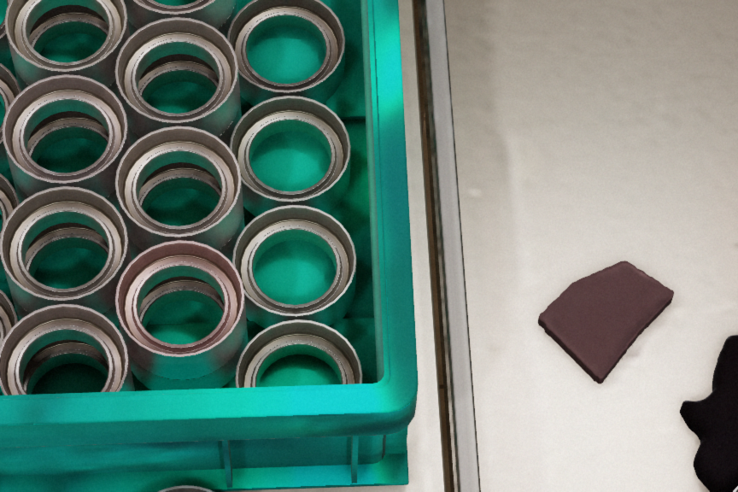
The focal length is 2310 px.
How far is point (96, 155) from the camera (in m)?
1.367
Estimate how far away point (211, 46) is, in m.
1.343
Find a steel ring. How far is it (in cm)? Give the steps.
Position in the image: (224, 222)
Endpoints: (116, 189), (241, 187)
Span in the image = sqrt((241 - 116)^2 + (189 - 187)^2) = 125 px
Actual span: about 7.0 cm
Depth = focal length * actual span / span in the image = 2310 * 7.0 / 125 = 129.4 cm
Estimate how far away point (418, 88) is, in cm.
140.2
